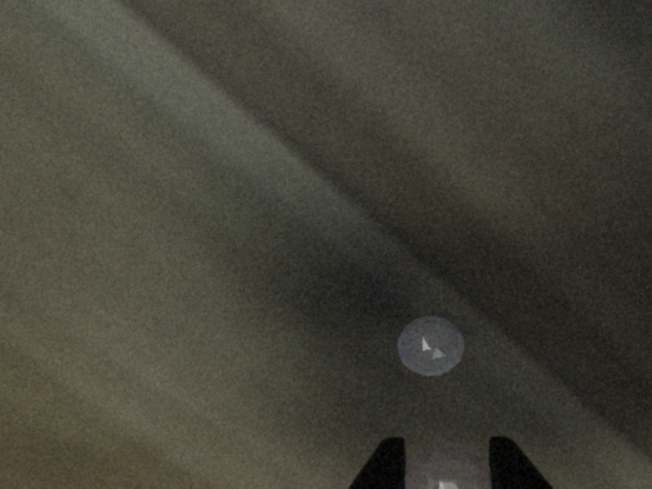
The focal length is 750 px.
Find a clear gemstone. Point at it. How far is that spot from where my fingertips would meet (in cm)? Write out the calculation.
Where the fingertips would meet: pixel (447, 471), depth ≈ 11.1 cm
Clear gemstone: pixel (427, 350), depth ≈ 13.0 cm
Ahead = object depth − fingertip depth = 13.0 − 11.1 = 1.9 cm
Right of the fingertips ≈ -0.3 cm
Down from the fingertips ≈ -1.4 cm
Straight-line distance = √(ahead² + right² + down²) = √(1.9² + (-0.3)² + (-1.4)²) = 2.4 cm
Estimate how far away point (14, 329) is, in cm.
13.6
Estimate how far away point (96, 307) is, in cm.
13.3
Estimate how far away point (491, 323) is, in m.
0.14
